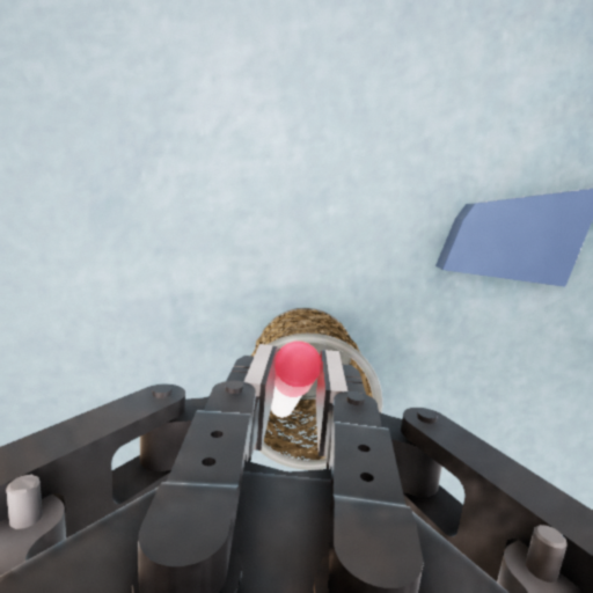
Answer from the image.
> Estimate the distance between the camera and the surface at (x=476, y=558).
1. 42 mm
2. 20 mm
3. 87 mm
3
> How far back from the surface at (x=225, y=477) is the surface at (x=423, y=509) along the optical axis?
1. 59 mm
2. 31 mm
2
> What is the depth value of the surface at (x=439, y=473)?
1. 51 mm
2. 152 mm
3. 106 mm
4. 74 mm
3
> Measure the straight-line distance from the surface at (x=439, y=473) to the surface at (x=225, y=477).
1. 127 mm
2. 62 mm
2
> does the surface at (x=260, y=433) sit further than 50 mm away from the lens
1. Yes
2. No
1
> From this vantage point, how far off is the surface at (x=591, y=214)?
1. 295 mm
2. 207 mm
1
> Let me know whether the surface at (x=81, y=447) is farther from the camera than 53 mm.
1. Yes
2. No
1
